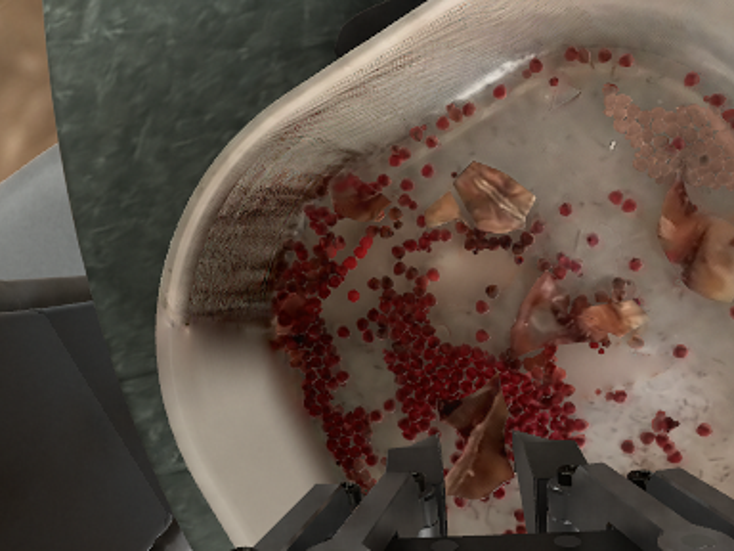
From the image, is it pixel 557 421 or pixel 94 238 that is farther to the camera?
pixel 94 238

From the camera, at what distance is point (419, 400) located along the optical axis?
294 millimetres

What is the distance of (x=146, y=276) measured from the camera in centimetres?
31.2

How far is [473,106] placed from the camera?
0.282 metres

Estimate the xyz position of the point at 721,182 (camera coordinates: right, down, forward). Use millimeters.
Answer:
(116, -30, 273)

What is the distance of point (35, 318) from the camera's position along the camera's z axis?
0.484m

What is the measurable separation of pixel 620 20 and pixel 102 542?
0.323 m

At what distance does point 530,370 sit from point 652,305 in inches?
1.84

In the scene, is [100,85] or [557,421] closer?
[557,421]

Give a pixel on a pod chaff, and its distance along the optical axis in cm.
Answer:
(484, 431), 22.4 cm

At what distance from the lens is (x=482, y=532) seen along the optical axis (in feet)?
0.978

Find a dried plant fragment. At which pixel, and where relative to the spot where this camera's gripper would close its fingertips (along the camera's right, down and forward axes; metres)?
[366,209], offset (-0.030, -0.068, 0.056)

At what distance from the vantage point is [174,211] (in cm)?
30.8

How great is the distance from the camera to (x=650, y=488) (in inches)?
5.86

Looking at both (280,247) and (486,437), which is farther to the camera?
(280,247)

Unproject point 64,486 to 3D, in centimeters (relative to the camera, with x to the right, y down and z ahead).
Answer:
(-14.3, 10.0, 39.7)

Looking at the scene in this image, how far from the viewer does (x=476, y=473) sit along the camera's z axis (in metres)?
0.229

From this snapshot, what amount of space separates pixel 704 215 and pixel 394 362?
0.375 ft

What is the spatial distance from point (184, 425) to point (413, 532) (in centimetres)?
9.7
